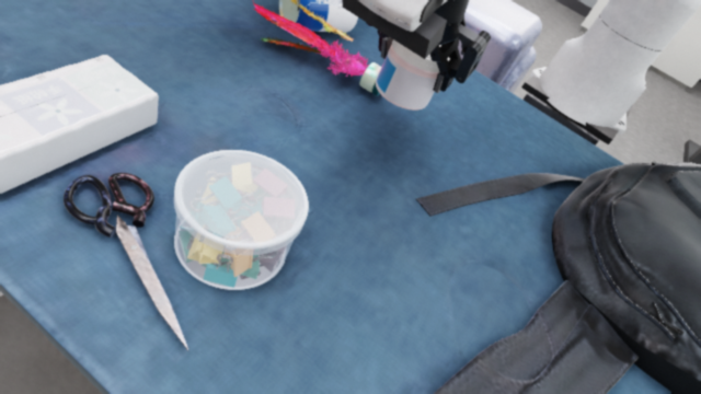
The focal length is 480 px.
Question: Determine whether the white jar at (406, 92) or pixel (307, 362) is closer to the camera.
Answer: pixel (307, 362)

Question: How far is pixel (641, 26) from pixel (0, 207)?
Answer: ~80.8 cm

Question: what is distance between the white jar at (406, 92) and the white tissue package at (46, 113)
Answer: ~35.5 cm

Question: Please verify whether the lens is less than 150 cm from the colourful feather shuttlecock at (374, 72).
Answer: yes

